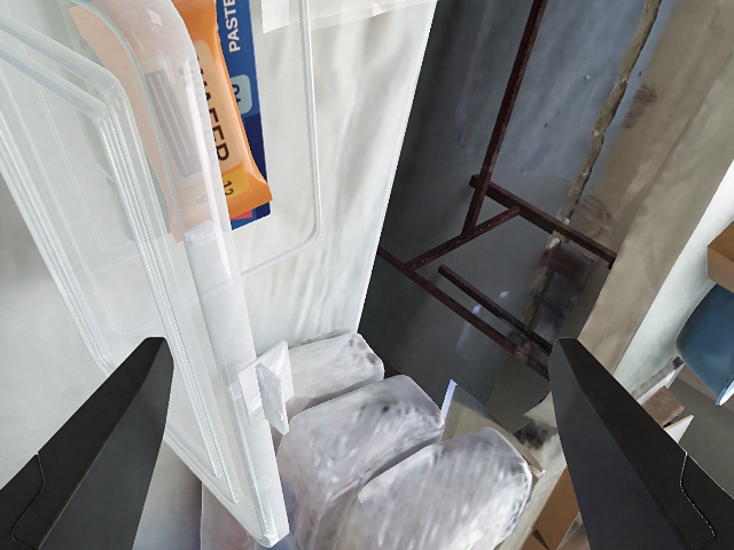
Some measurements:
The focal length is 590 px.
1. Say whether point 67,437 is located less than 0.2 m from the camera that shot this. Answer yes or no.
yes
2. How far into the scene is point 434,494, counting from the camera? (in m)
~0.307 m
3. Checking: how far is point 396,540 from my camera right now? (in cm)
~27.7 cm
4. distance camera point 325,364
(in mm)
~361 mm
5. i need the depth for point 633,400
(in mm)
~113 mm
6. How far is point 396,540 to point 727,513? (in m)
~0.209 m
